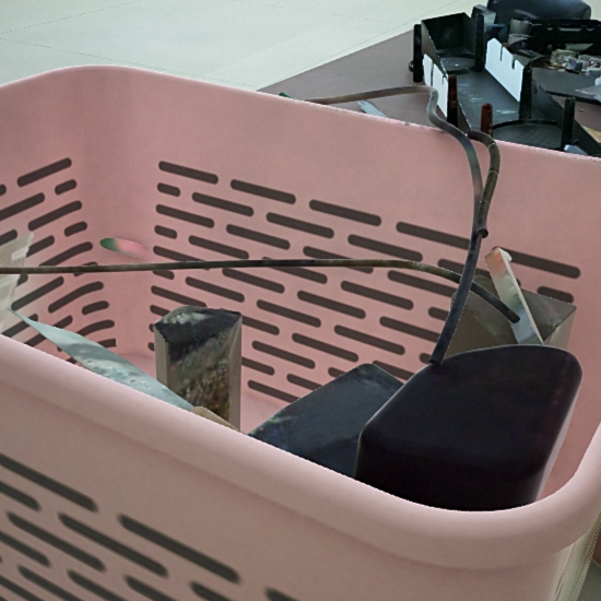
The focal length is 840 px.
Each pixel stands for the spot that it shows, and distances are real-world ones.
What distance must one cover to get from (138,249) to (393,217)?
0.732ft

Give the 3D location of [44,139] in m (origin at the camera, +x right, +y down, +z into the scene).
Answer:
(-0.191, -0.120, 0.624)

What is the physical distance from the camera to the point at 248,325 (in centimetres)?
65.2

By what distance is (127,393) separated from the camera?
280 mm

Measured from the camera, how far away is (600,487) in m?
0.256

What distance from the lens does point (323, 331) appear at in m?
0.620

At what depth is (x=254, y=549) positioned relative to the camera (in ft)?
0.945

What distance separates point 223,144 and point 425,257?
172mm

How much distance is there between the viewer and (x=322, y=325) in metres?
0.619

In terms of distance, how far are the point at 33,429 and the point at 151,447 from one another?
0.204ft

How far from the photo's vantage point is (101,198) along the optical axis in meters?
0.670

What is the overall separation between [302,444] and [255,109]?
0.294 m

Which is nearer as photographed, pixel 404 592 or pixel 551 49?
pixel 404 592

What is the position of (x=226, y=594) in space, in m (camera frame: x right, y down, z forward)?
(-0.027, 0.108, 0.309)

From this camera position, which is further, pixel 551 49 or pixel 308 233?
pixel 551 49

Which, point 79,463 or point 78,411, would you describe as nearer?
point 78,411

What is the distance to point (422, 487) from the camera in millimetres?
336

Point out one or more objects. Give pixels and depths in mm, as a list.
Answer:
- dark cord [473,252]: 412 mm
